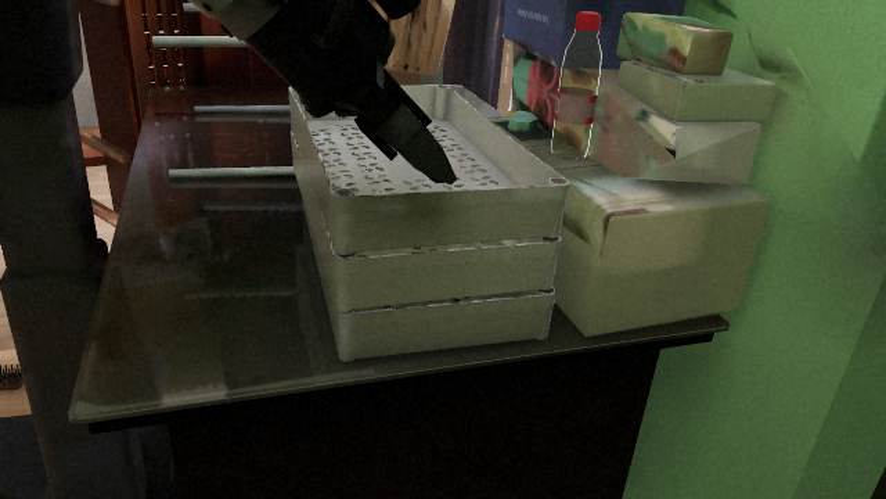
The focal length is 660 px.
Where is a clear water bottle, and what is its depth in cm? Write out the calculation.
Location: (589, 53)
Opposite edges: (568, 159), (585, 30)
Size in pixels = √((585 - 568)² + (159 - 30)²) = 130 px
Physical size ≈ 13.0 cm
Depth = focal length × physical size / size in pixels = 660 × 13.0 / 130 = 66.0 cm
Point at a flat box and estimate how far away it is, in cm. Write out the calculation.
Location: (648, 81)
Opposite edges: (624, 89), (773, 100)
Size in pixels = √((773 - 624)² + (100 - 89)²) = 149 px
Physical size ≈ 13.8 cm
Depth = focal length × physical size / size in pixels = 660 × 13.8 / 149 = 61.1 cm
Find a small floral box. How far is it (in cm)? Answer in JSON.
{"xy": [699, 53], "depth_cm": 60.3}
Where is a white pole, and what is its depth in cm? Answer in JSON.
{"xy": [227, 171], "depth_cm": 93.6}
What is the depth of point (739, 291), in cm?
68.1
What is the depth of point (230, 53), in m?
1.426
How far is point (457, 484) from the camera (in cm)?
74.3
